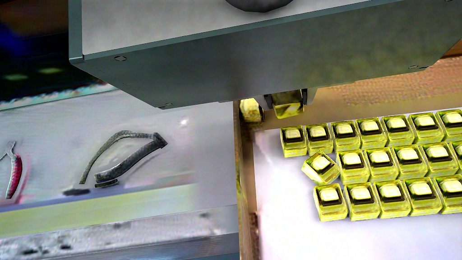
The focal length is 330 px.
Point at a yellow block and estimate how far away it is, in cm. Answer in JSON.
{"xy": [388, 205], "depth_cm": 24.6}
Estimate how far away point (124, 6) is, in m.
0.123
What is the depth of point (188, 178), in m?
0.460
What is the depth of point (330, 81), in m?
0.179
